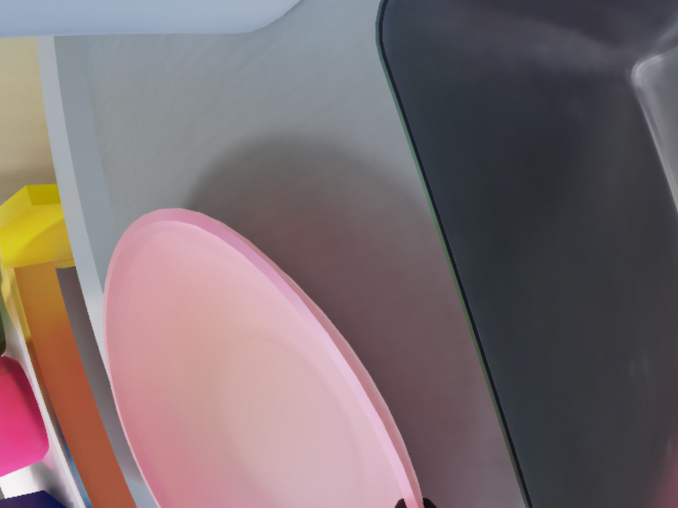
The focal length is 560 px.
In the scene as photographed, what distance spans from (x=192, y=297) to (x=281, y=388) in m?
0.056

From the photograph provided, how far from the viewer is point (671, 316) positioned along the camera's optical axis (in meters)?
0.285

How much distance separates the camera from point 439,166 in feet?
0.548

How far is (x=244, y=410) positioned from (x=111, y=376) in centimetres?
7.7

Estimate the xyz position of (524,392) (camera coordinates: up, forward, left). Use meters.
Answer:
(-0.046, 0.171, -0.059)

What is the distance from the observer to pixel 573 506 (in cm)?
17.7

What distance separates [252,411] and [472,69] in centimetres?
16.9

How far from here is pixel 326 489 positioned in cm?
21.4

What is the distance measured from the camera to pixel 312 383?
0.670 feet

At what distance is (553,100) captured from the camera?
9.35 inches

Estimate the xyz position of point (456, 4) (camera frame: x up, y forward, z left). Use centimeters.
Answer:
(8.6, 17.7, -4.1)

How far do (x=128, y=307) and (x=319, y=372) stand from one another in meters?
0.107

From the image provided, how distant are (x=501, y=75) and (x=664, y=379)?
0.606ft

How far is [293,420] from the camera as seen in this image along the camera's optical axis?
21.8cm

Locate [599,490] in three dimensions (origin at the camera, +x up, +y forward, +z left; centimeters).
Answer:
(-9.7, 19.1, -9.9)

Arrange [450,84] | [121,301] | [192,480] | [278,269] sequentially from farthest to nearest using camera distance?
[192,480]
[121,301]
[450,84]
[278,269]

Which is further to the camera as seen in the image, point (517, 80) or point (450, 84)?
point (517, 80)

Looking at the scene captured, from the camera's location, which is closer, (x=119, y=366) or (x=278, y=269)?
(x=278, y=269)

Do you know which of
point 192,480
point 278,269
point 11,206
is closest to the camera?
point 278,269

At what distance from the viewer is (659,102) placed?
0.348 metres

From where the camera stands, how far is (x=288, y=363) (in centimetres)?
21.1

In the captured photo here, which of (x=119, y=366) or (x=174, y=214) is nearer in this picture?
(x=174, y=214)

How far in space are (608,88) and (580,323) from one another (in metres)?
0.175
